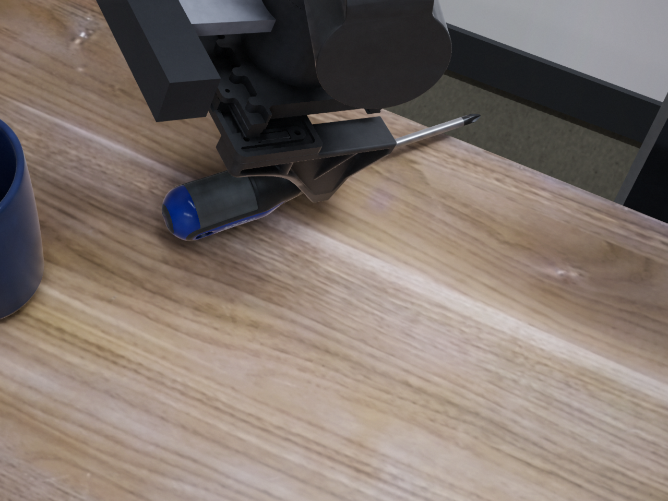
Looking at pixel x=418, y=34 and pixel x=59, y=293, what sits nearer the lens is pixel x=418, y=34.
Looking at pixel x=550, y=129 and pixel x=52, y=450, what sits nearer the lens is pixel x=52, y=450.
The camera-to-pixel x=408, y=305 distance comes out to 23.3 inches.
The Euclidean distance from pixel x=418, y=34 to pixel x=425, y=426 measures 9.2 inches.
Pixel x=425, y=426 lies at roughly 21.8 inches from the camera.
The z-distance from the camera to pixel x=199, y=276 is 23.4 inches.
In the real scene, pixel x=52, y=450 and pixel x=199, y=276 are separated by 5.1 inches, point to point.
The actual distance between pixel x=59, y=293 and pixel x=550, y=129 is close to 54.2 inches.
